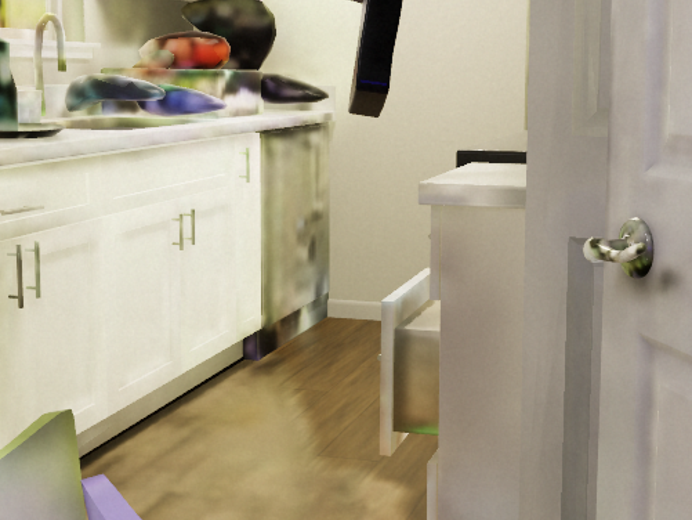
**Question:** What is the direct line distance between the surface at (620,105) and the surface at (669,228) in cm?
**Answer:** Best guess: 16.3 centimeters.

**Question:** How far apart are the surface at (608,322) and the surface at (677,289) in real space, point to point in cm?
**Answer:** Estimated: 15.6 centimeters.

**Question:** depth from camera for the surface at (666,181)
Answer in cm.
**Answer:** About 107.6 centimeters from the camera.

